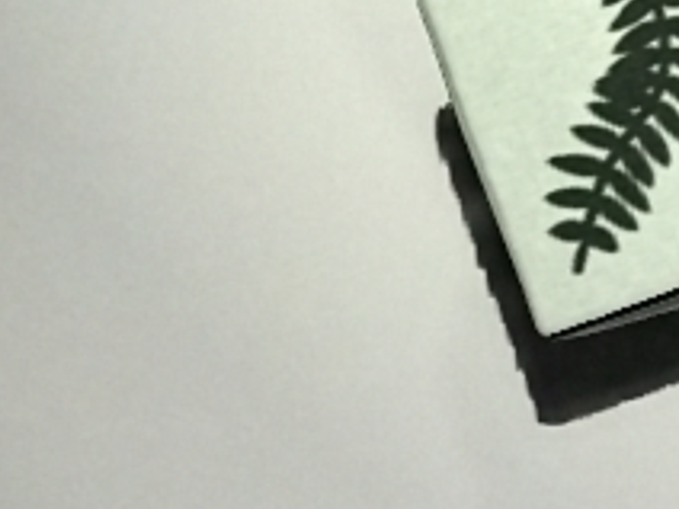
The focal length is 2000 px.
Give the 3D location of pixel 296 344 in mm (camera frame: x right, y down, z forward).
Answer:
(-11, 22, 501)

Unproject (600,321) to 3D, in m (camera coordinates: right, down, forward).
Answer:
(0.051, 0.013, 0.393)

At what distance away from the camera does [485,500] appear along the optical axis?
1.593ft

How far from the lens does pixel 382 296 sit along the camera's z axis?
19.40 inches

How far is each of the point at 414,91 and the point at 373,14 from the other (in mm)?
22

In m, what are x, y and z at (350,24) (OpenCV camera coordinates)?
(0.003, -0.056, 0.493)

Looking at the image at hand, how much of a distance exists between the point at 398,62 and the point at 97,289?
0.100 m

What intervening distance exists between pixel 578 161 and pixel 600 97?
0.013m

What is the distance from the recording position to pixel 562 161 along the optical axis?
0.394m

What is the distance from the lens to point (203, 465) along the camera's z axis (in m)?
0.512

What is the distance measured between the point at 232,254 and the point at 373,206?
0.040 meters

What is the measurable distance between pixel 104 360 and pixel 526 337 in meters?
0.113

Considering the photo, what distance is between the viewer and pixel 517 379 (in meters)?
0.481

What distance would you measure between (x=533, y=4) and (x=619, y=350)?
4.33 inches

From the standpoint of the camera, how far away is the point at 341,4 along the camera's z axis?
49.3 centimetres

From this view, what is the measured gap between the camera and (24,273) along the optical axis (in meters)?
0.528

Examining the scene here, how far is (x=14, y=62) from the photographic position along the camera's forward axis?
526mm

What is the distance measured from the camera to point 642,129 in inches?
15.29
